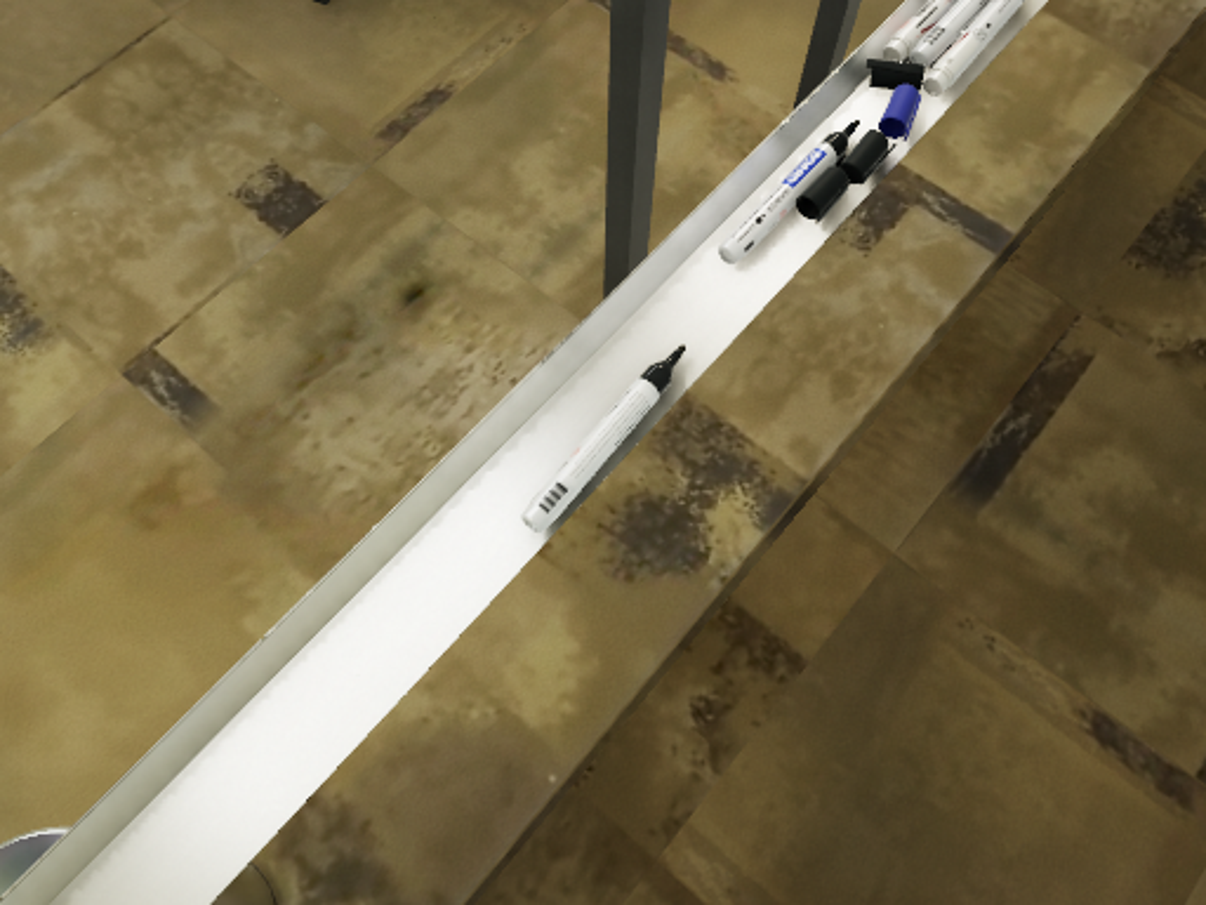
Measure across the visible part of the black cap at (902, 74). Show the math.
Physical size ≈ 3.0 cm
Edge pixels: (871, 73), (923, 76)
Size in the image = √((923 - 871)² + (76 - 73)²) = 52 px
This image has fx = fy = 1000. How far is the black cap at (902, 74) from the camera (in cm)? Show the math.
Distance from the camera = focal length · physical size / size in the image = 1000 · 3.0 / 52 = 57.7 cm
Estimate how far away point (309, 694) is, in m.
0.46
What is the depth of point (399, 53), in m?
1.72
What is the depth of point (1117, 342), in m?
1.49
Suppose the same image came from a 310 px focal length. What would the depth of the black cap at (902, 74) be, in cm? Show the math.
Distance from the camera = focal length · physical size / size in the image = 310 · 3.0 / 52 = 17.9 cm
